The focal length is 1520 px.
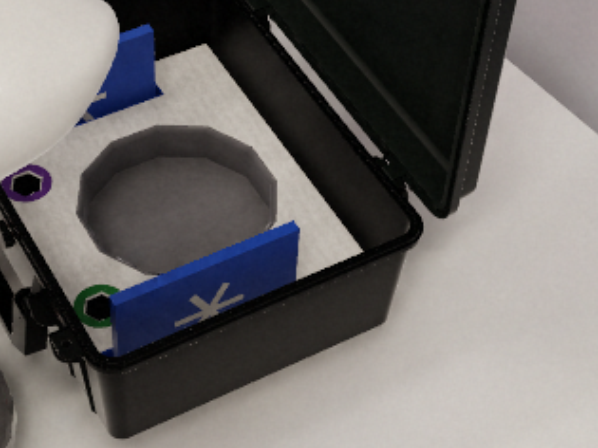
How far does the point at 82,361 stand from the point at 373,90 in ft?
0.831

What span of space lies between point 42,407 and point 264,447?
0.138m

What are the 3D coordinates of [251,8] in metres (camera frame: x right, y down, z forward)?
(-0.032, -0.144, 1.012)

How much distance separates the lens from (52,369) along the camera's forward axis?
94.1cm

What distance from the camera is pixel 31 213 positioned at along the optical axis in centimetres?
96.4

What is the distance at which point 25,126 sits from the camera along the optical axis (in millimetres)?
489

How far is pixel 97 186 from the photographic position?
3.306ft

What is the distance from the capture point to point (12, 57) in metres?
0.487

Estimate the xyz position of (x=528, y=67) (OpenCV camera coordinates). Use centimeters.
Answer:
(17.2, -11.7, 114.0)

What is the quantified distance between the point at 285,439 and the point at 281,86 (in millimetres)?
234

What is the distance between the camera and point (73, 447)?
0.906 m

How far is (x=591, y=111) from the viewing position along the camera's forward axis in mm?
1103

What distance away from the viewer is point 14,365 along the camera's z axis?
0.941 meters

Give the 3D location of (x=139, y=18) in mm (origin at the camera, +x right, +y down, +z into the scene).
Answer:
(-109, -141, 1035)

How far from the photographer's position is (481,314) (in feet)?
3.233

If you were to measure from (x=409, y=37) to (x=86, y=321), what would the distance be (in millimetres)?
258
